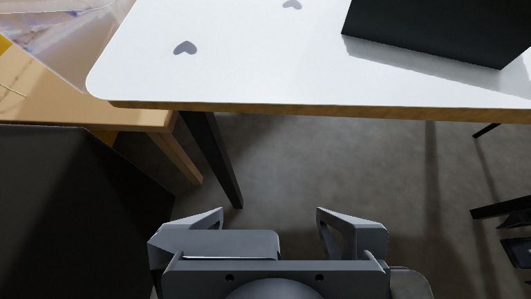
whats the distance to the spot at (x=184, y=88) from the gripper fingers
[m]
Answer:
about 0.162 meters
What is the Euclidean distance from the gripper fingertips to the spot at (x=397, y=57) (m)?
Answer:
about 0.243 meters
How far must I translate sideways so my jaws align with the spot at (x=408, y=84) (m)?
Answer:
0.157 meters right
How far above or below the gripper's pointing line is the spot at (x=408, y=84) in the wrist camera image (m)?
Answer:
0.124 meters up
Estimate how much forward motion is left before the fingertips come level with the spot at (x=408, y=84). [m]
Answer:
about 0.064 meters
